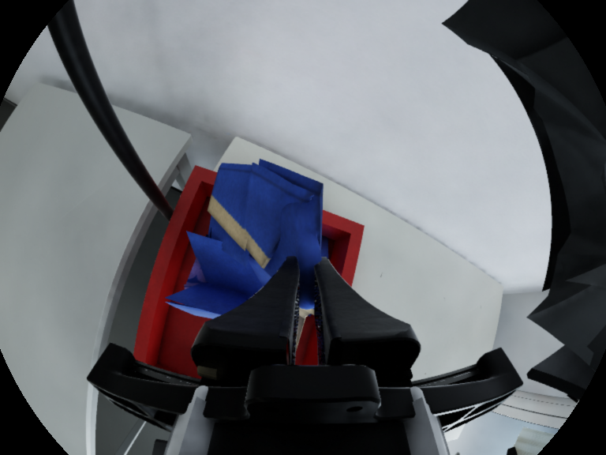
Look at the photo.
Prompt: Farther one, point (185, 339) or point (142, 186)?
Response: Point (185, 339)

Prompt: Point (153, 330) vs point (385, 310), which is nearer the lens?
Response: Point (153, 330)

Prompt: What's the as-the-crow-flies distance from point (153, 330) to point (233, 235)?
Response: Approx. 23.1 cm

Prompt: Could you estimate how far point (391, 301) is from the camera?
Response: Approx. 43.4 cm

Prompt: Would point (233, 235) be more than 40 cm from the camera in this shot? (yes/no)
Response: No

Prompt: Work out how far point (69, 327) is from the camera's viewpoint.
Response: Approx. 23.4 cm

